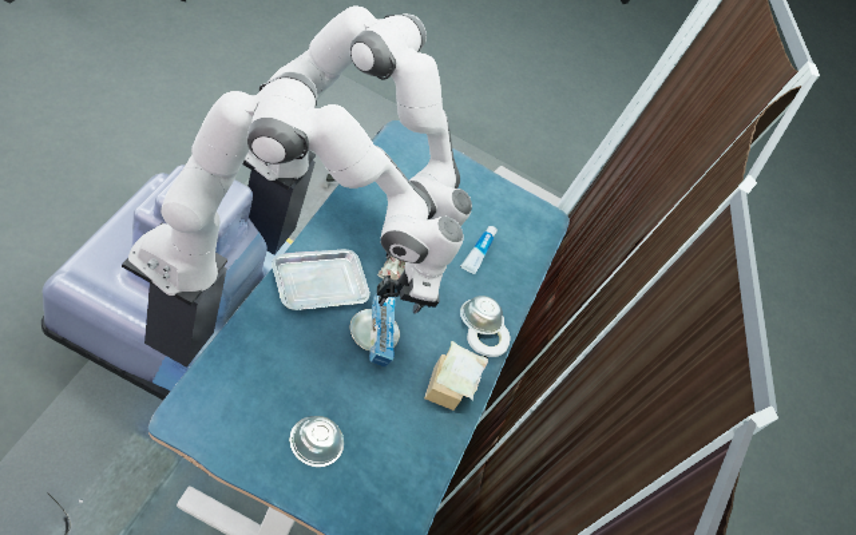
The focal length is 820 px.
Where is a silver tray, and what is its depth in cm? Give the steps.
Position in the image: (329, 280)
Opposite edges: (277, 283), (363, 274)
Size in pixels = sqrt((363 - 277)**2 + (283 - 274)**2) = 86 px
True size ~ 24.5 cm
Distance = focal length * true size / size in pixels = 820 * 24.5 / 86 = 233.6 cm
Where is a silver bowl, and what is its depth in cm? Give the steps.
Position in the image: (316, 444)
Opposite edges: (290, 441), (343, 441)
Size in pixels = 343 - 290 = 53 px
True size ~ 12.5 cm
Distance = focal length * true size / size in pixels = 820 * 12.5 / 53 = 193.4 cm
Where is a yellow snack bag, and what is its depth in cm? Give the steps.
Position in the image: (466, 375)
Opposite edges: (442, 362), (480, 378)
Size in pixels = sqrt((480 - 442)**2 + (378 - 362)**2) = 41 px
True size ~ 10.6 cm
Distance = focal length * true size / size in pixels = 820 * 10.6 / 41 = 212.0 cm
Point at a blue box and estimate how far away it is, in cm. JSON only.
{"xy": [383, 318], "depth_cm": 216.4}
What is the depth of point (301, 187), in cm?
251.7
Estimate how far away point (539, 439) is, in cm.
186.0
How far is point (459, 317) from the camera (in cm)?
232.2
